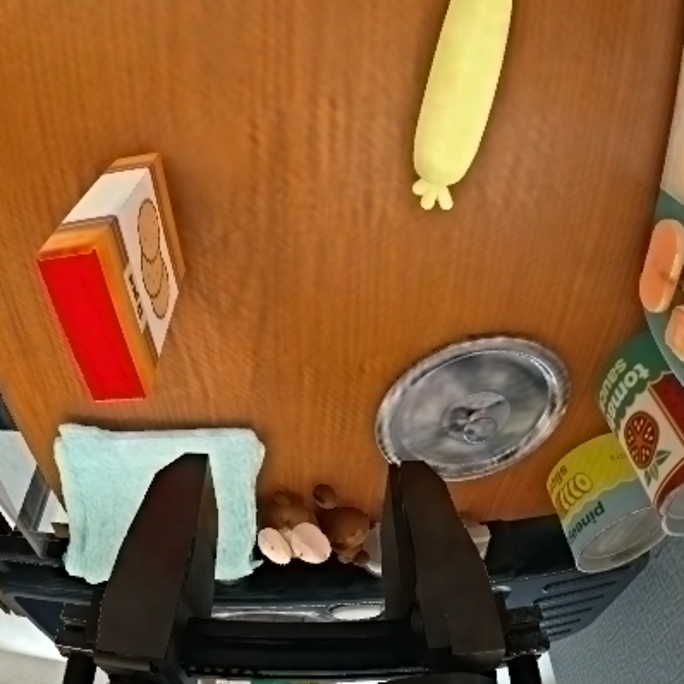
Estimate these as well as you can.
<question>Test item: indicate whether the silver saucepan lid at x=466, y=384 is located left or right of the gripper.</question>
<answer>Right.</answer>
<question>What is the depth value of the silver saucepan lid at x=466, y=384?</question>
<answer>About 0.235 m.</answer>
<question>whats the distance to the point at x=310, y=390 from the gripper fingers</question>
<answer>About 0.111 m.</answer>
